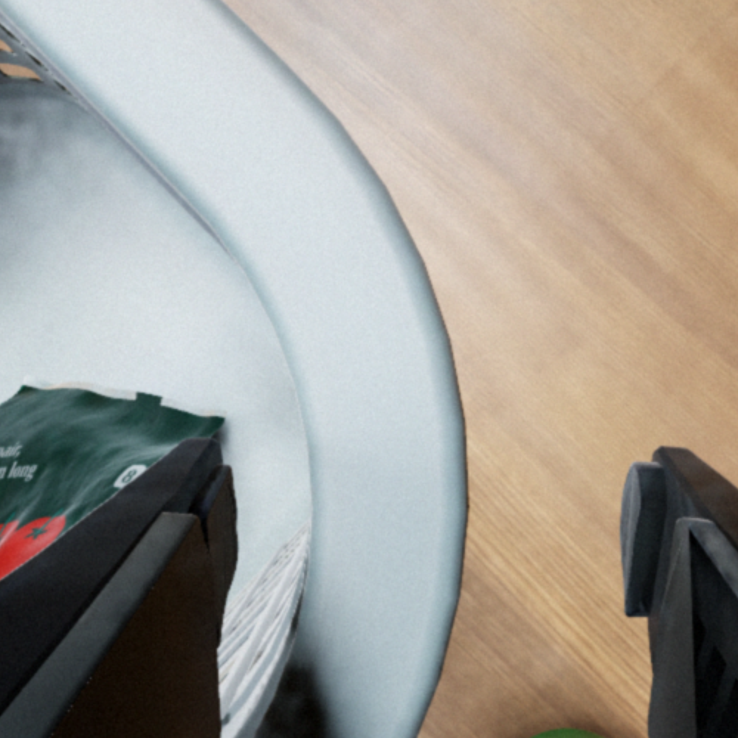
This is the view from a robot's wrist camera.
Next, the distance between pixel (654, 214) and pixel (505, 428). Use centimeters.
~11.4 centimeters
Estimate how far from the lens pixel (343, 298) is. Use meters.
I'd say 0.101 meters.
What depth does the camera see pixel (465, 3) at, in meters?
About 0.381 meters.
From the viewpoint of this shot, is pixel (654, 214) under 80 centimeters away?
Yes
